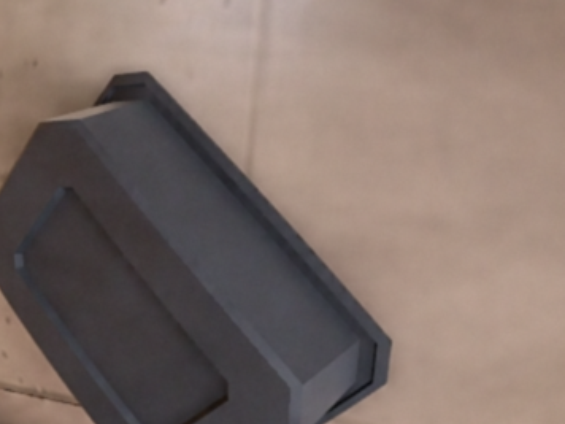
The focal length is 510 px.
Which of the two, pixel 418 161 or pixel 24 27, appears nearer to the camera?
pixel 418 161

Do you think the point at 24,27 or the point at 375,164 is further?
the point at 24,27

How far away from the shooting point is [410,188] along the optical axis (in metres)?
0.195

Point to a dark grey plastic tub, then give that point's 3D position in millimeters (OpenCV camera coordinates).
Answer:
(230, 334), at (-17, 41, 168)

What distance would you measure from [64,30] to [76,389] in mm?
182

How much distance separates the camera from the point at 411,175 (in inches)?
7.62

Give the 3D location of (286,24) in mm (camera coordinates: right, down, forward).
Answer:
(4, -76, 199)

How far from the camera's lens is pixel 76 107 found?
24.4 cm

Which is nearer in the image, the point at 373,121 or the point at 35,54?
the point at 373,121

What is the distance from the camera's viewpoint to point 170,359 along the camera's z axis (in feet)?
0.598

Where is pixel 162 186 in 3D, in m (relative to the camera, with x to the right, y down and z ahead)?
(-0.045, -0.009, 0.186)

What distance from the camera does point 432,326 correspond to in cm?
20.0

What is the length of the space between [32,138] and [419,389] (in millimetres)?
194

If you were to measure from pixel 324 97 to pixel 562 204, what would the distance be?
0.103 m

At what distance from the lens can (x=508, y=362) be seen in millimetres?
191

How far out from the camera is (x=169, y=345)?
18.2cm

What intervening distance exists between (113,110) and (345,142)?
9.6 cm

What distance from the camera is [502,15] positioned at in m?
0.170
